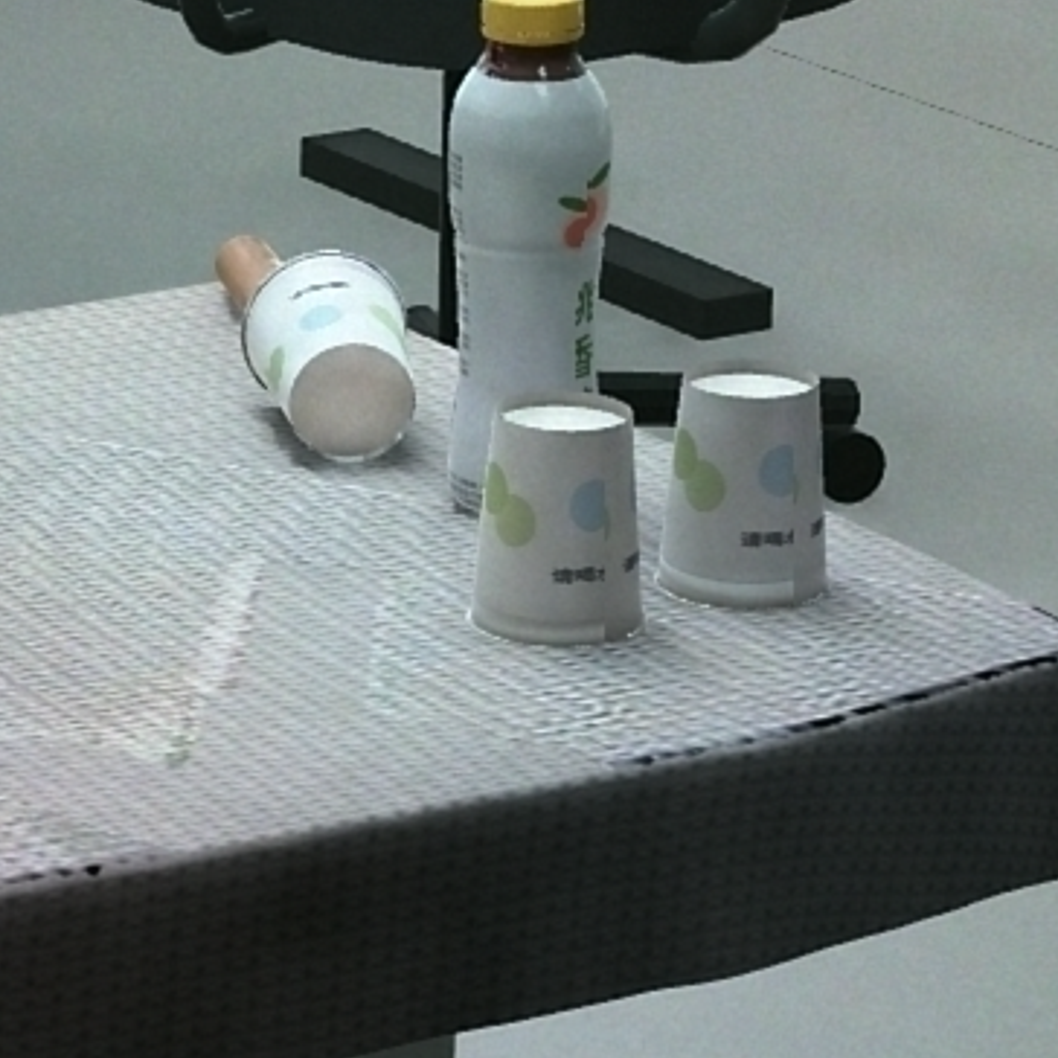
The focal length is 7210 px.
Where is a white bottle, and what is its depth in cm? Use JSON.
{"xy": [518, 135], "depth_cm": 288.4}
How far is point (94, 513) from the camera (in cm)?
293.8
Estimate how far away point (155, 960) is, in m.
2.561
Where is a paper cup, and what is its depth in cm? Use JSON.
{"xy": [751, 411], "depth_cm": 281.4}
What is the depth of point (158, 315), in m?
3.220
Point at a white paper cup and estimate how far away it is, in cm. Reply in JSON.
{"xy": [315, 326], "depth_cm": 301.0}
